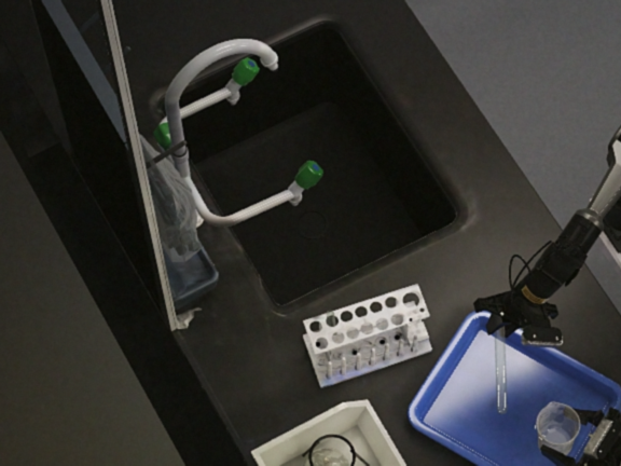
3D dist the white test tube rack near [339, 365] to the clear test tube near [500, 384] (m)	0.35
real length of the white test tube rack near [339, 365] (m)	0.25
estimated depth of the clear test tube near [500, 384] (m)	3.31
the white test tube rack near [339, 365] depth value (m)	3.50
